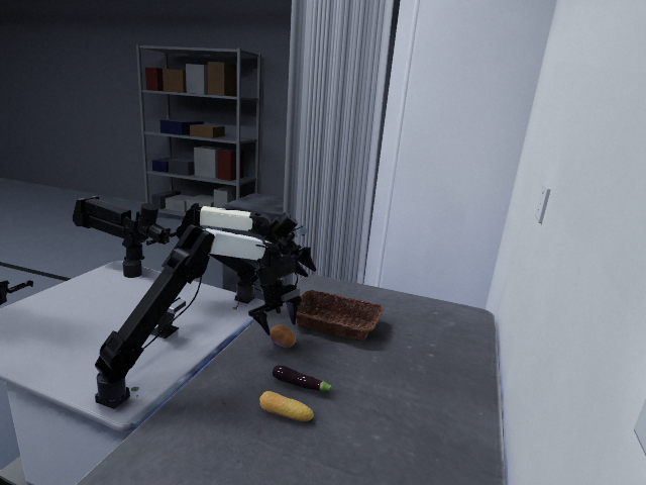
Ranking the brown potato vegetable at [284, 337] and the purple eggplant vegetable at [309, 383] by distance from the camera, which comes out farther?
The brown potato vegetable.
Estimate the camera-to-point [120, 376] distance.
38.8 in.
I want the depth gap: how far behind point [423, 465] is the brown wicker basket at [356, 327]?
16.2 in.
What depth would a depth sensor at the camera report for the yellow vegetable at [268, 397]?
39.9 in.
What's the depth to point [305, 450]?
36.4 in.
